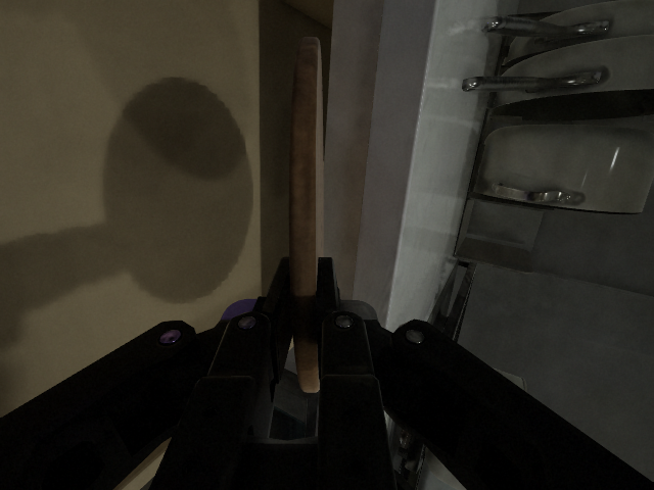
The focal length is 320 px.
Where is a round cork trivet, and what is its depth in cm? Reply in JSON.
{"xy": [306, 224], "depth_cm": 9.8}
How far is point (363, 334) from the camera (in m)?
0.08
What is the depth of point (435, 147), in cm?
28.7
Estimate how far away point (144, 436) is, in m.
0.08
